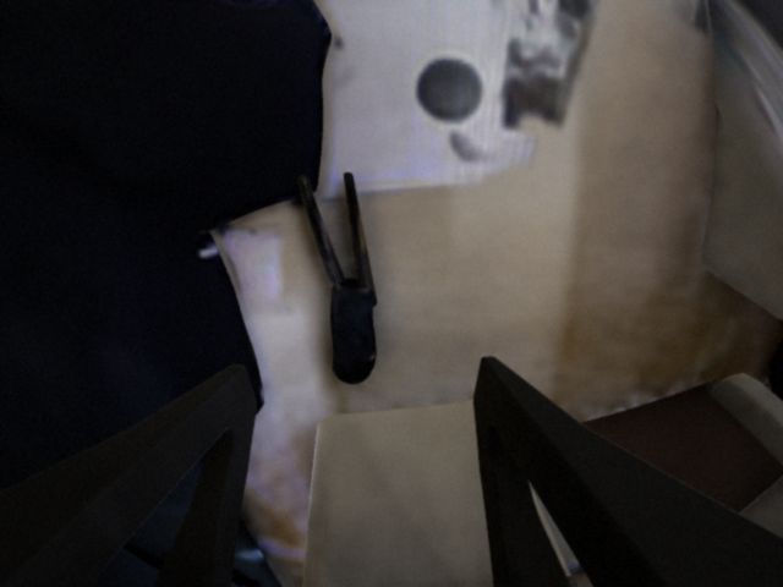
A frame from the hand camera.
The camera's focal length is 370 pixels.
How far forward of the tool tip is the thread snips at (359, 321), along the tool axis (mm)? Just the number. 43
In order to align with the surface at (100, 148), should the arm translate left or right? left
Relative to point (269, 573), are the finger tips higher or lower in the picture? higher
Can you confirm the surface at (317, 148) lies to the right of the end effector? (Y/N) N
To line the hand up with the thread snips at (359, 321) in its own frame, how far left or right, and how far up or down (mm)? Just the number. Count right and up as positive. [-4, -13]
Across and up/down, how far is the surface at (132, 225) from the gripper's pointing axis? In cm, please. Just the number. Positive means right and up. [-8.5, 2.5]
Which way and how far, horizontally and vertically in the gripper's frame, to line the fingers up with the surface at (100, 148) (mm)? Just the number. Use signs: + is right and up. [-92, 54]
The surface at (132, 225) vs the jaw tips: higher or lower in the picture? higher
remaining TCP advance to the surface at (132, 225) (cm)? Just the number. 4.6
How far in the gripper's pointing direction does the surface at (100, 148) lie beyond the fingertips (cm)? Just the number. 4.5
